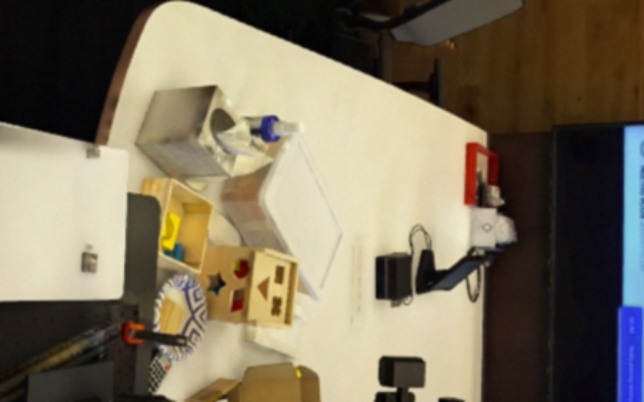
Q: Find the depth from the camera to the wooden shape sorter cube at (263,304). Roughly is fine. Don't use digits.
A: One hundred forty-three centimetres
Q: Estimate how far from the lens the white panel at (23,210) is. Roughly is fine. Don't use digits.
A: Eighty-nine centimetres
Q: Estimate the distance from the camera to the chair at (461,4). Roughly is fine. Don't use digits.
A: Two hundred sixty-five centimetres
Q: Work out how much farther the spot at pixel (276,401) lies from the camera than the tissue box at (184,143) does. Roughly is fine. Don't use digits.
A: Twenty-eight centimetres
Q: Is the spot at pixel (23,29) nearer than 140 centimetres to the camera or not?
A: No
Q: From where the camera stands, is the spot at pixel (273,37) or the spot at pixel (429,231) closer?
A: The spot at pixel (273,37)
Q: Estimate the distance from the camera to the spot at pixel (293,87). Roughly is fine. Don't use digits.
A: One hundred eighty centimetres
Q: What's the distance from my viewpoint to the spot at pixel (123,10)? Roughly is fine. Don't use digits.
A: Two hundred thirty-nine centimetres
